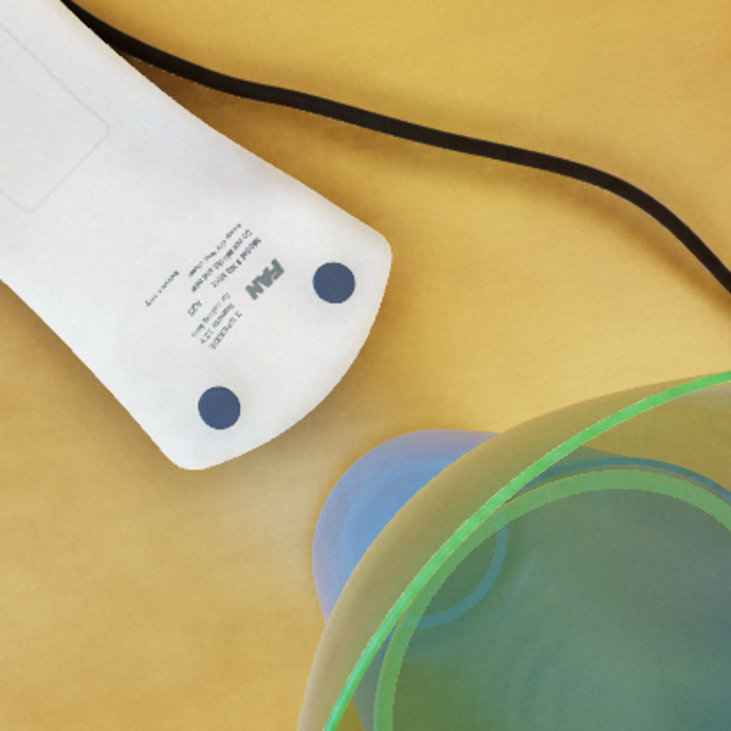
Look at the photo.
Let me know how far beyond the point at (28, 235) the point at (156, 581) sits along the viewing direction.
(A) 2 centimeters
(B) 6 centimeters
(C) 4 centimeters
C
Please estimate how far the point at (584, 92) lies from the point at (28, 235).
(A) 6 centimeters
(B) 13 centimeters
(C) 26 centimeters
B
how far is it the black power cord located at (695, 242) to the point at (567, 11)
(A) 6 centimeters
(B) 12 centimeters
A
